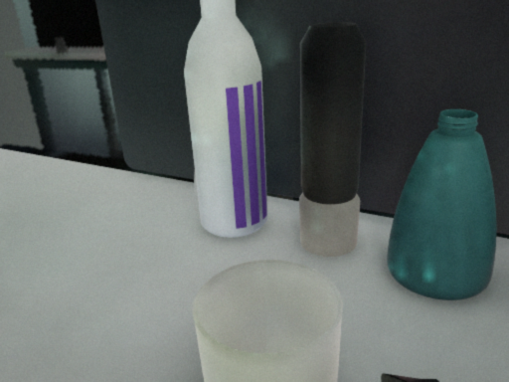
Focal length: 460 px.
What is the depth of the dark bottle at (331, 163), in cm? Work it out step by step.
Real span: about 20.0 cm
Edges: (331, 256), (333, 21)
Span in pixels = sqrt((333 - 331)^2 + (256 - 21)^2) = 235 px
Distance from the camera = focal length * real span / span in pixels = 460 * 20.0 / 235 = 39.1 cm
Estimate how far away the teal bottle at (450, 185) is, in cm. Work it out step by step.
Real span: about 14.5 cm
Edges: (434, 298), (461, 109)
Span in pixels = sqrt((461 - 434)^2 + (298 - 109)^2) = 191 px
Distance from the camera = focal length * real span / span in pixels = 460 * 14.5 / 191 = 34.9 cm
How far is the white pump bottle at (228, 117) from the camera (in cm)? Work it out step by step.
Real span: about 6.8 cm
Edges: (189, 121), (263, 114)
Span in pixels = sqrt((263 - 189)^2 + (121 - 114)^2) = 74 px
Distance from the camera = focal length * real span / span in pixels = 460 * 6.8 / 74 = 42.3 cm
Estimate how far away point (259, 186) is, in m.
0.452
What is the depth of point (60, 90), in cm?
129.3
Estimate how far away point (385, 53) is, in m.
0.401
